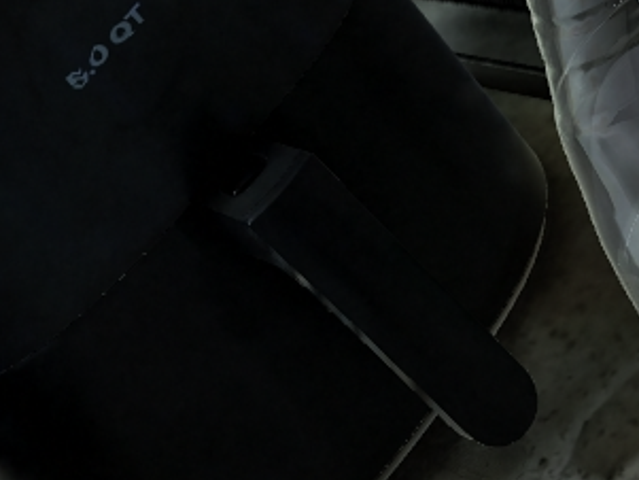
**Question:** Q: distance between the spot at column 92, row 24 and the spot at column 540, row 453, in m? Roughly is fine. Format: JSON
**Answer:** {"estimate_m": 0.23}

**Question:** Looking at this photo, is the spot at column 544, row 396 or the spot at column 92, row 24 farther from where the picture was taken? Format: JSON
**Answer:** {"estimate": "spot at column 544, row 396"}

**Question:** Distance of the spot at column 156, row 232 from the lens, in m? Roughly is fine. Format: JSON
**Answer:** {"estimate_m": 0.53}

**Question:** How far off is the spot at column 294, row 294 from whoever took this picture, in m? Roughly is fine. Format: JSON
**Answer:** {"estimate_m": 0.56}

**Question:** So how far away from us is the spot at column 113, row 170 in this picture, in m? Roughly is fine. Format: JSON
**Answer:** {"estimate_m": 0.51}

